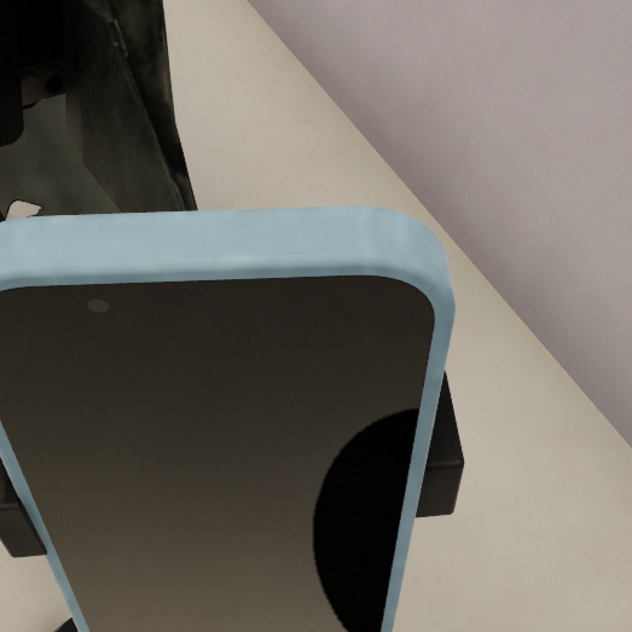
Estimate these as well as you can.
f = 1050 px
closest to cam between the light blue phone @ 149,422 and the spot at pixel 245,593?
the light blue phone @ 149,422

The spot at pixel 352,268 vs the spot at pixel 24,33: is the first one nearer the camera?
yep

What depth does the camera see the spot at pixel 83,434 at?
about 175 mm

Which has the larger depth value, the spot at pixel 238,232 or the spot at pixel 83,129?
the spot at pixel 83,129

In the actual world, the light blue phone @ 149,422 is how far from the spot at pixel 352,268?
about 49 mm

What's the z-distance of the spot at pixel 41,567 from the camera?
about 399 mm

